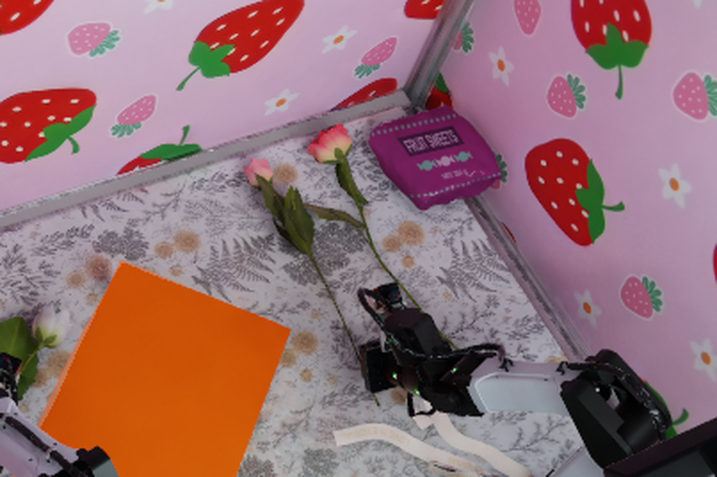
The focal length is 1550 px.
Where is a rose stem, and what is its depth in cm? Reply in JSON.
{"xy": [280, 207], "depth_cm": 237.6}
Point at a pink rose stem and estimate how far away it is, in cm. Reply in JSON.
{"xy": [333, 141], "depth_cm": 246.5}
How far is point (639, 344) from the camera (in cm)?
232.1
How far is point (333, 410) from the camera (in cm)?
225.9
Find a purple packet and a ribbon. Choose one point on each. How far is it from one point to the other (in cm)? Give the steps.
Purple packet: at (445, 155), depth ≈ 249.2 cm
Ribbon: at (353, 436), depth ≈ 223.6 cm
Gap across the image ≈ 44.2 cm
Depth gap = 249.2 - 223.6 = 25.6 cm
Total distance = √(gap across the image² + depth gap²) = √(44.2² + 25.6²) = 51.1 cm
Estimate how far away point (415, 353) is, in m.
2.062
